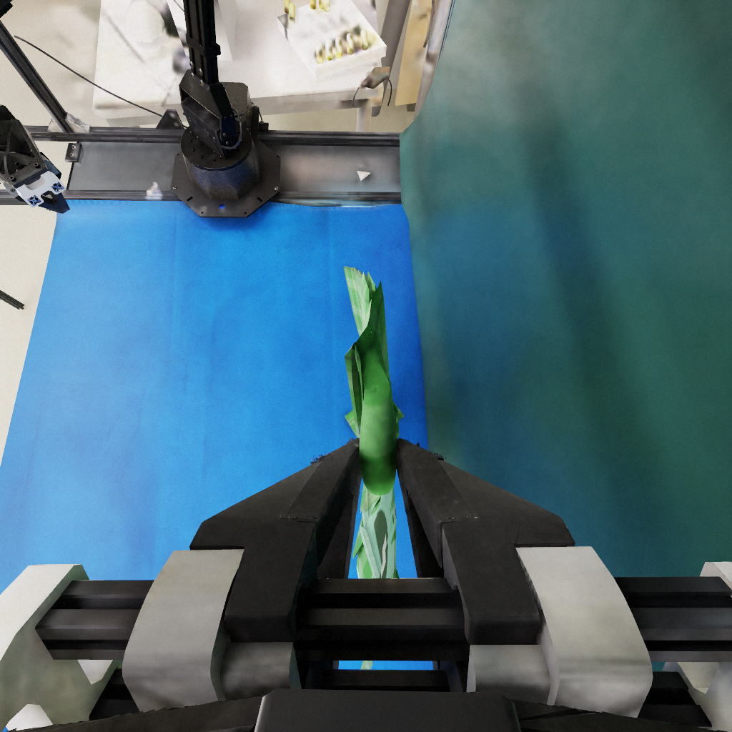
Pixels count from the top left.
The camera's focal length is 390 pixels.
Prompt: Okay, how far behind the surface at (251, 505) does the surface at (546, 156) sit?
Response: 27.4 cm

Prompt: Okay, how far behind the green cloth at (379, 414) does the surface at (442, 72) sit?
Response: 53.7 cm

Prompt: Okay, how far behind the surface at (274, 713) does the surface at (188, 572) sit?
Response: 2.9 cm

Prompt: Okay, how far behind the surface at (233, 530) does the surface at (493, 201) sit?
Response: 40.4 cm

Prompt: Judging from the image, how far is the green cloth at (379, 414) from the surface at (493, 201)?
Response: 43.9 cm

Prompt: What's the as-the-crow-flies distance from the surface at (233, 530) to the surface at (251, 505)?
Response: 1.0 cm

